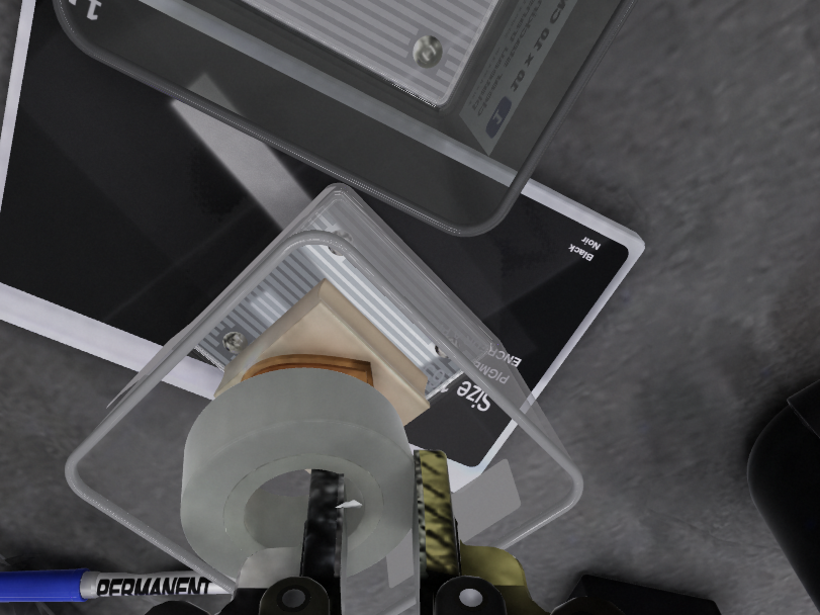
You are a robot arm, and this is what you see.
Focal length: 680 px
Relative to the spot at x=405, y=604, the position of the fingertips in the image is higher.
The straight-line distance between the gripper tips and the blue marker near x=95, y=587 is 21.6 cm.
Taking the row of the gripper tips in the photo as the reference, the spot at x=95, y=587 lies below it.
